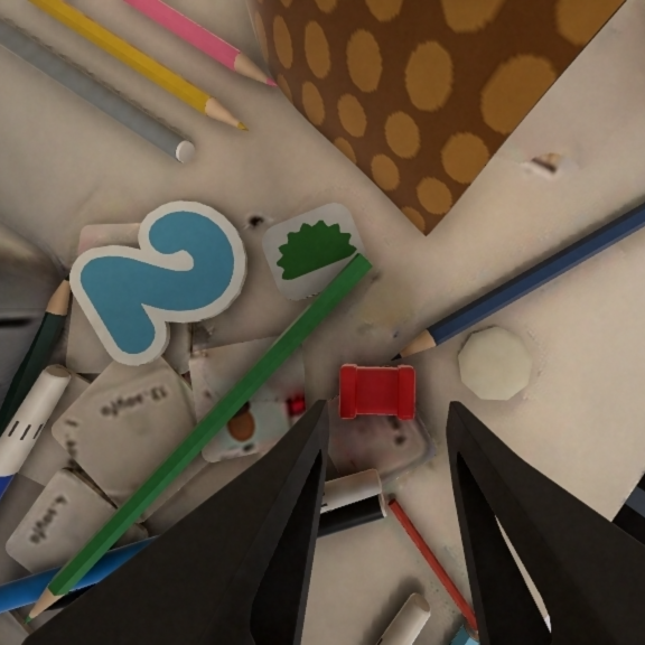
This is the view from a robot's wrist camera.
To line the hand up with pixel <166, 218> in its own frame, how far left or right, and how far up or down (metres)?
0.083 metres to the left and 0.051 metres up

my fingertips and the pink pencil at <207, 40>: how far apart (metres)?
0.151 metres

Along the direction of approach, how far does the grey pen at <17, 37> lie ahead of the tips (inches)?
3.1 inches

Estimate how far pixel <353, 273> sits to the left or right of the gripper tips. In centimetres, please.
1.3 centimetres to the left

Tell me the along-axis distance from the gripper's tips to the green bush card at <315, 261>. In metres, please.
0.041 metres

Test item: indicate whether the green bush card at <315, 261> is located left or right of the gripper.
Left

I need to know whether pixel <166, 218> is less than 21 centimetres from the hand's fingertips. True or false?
True

